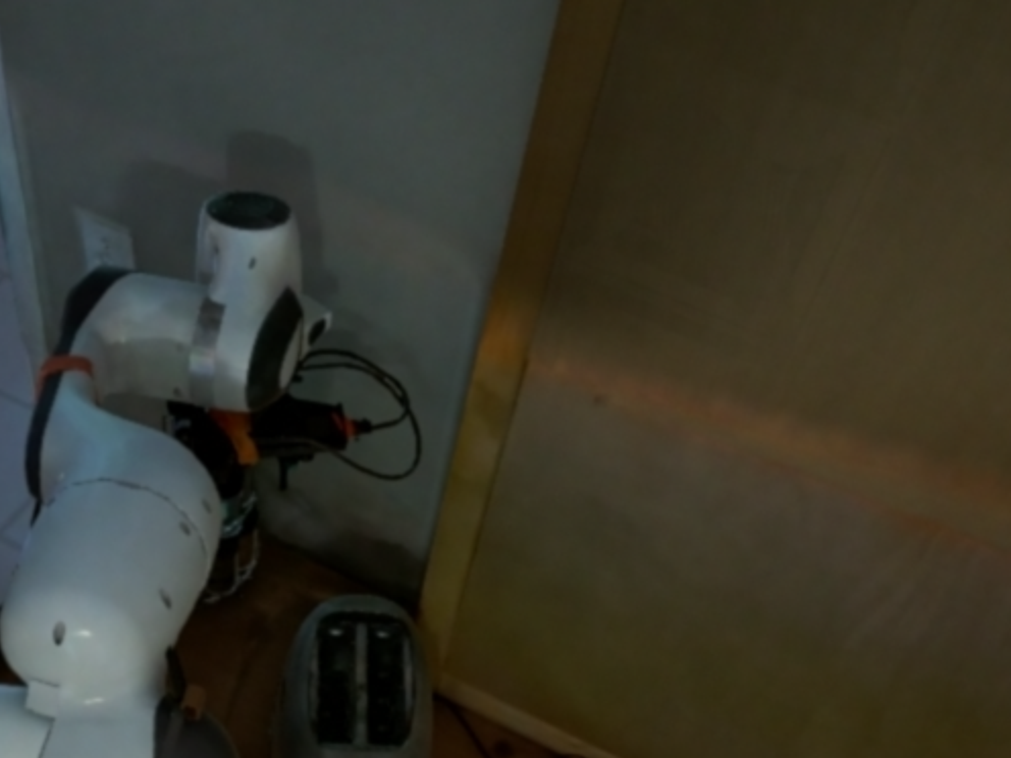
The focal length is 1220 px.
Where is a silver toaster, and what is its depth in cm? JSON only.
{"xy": [363, 710], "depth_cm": 123.6}
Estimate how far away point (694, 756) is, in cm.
132.8
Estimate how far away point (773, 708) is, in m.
1.227
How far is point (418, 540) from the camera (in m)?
1.478
